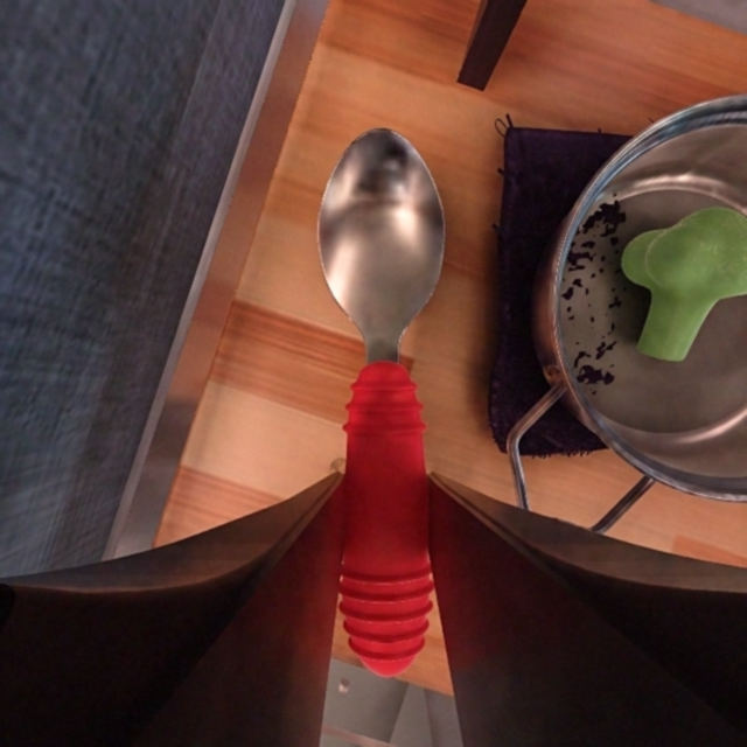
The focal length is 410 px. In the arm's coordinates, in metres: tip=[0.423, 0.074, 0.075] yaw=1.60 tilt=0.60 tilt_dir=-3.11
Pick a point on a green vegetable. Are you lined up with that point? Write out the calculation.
Green vegetable: at (718, 265)
Where the gripper would land, going straight down: (379, 453)
Offset right in the image: about 0.082 m
Offset up in the image: about 0.055 m
Image right, in the arm's axes = (cos(yaw), sin(yaw)) = (cos(1.60), sin(1.60)) = (-0.029, 1.000)
Image up, in the arm's axes = (-sin(yaw), cos(yaw)) = (-1.000, -0.029)
Move = offset right * image right + offset up * image up = 0.082 * (-0.029, 1.000) + 0.055 * (-1.000, -0.029) = (-0.057, 0.080) m
Goal = tip + move = (0.423, 0.074) + (-0.057, 0.080) = (0.366, 0.154) m
Distance to move = sqrt((-0.057)^2 + 0.080^2) = 0.098 m
Lined up (within 0.02 m)? 0.098 >= 0.02, so no
